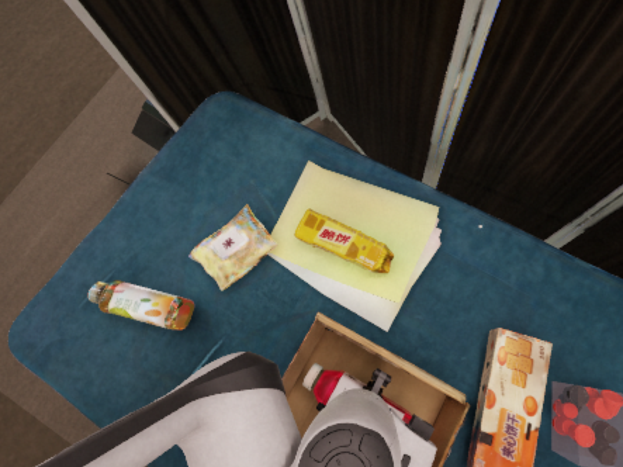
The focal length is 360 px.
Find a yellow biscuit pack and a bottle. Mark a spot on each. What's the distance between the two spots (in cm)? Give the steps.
Yellow biscuit pack: pixel (334, 229), depth ≈ 66.1 cm
Bottle: pixel (130, 300), depth ≈ 63.5 cm
Offset across the image ≈ 38.4 cm
Depth offset = 66.1 − 63.5 = 2.6 cm
Straight-line distance = √(offset across the image² + depth offset²) = √(38.4² + 2.6²) = 38.5 cm
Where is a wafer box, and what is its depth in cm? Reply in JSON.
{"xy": [518, 425], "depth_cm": 55.3}
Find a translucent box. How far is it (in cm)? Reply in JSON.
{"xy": [601, 440], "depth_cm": 51.3}
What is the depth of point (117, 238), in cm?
74.2
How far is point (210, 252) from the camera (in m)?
0.685
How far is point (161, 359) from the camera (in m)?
0.663
